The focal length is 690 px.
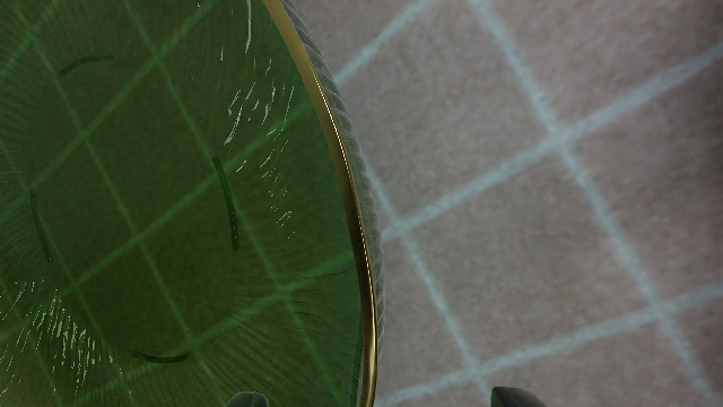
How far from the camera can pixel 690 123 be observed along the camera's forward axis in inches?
5.02

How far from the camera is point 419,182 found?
162 millimetres

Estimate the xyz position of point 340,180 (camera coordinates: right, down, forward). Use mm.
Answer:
(-4, -4, 124)

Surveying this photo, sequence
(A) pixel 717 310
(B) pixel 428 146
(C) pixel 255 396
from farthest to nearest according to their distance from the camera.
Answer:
(B) pixel 428 146 → (A) pixel 717 310 → (C) pixel 255 396

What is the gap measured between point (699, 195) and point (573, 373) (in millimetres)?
49

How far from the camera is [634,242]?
0.449ft

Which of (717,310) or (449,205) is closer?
(717,310)

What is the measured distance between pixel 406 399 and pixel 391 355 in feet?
0.041

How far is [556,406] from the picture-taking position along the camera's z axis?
15.7cm

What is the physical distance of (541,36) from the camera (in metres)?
0.137

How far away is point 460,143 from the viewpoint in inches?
5.99

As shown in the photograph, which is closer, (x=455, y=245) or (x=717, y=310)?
(x=717, y=310)

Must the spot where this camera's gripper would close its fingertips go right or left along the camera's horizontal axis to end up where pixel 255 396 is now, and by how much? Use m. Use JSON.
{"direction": "left", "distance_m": 0.020}

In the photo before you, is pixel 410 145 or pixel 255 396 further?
pixel 410 145

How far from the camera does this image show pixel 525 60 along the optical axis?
0.140 m

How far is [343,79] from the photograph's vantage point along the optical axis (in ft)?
0.551

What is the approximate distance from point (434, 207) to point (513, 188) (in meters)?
0.022

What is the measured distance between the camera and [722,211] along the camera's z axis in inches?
5.05

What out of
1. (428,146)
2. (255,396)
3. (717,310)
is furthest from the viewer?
(428,146)

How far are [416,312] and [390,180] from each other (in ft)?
0.113

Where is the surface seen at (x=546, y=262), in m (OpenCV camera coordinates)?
(0.040, 0.013, 0.149)

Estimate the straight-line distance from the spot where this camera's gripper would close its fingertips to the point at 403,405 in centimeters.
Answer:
6.9

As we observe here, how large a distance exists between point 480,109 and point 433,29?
0.065 ft

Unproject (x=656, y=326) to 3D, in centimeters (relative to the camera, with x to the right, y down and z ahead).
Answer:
(6.0, 2.5, 13.8)

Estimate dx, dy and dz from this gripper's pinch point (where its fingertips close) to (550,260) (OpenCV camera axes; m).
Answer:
(0.037, -0.027, 0.032)
